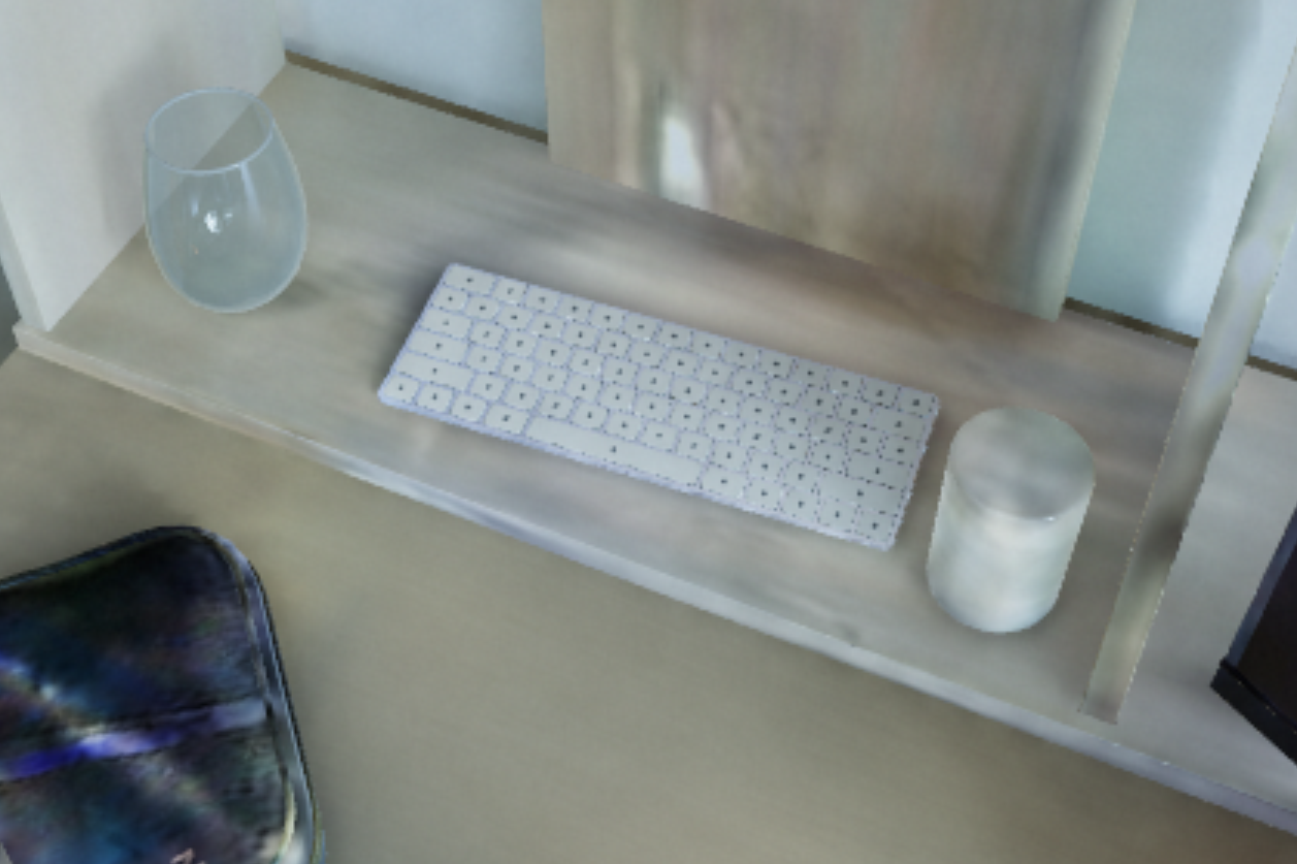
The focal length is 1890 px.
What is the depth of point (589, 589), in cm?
93.1
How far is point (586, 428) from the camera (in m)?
0.968
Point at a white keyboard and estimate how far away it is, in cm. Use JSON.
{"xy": [778, 419], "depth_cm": 96.8}
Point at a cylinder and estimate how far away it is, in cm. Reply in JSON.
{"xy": [1023, 487], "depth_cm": 83.3}
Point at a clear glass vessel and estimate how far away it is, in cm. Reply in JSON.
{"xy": [233, 205], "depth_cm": 95.4}
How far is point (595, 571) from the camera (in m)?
0.938
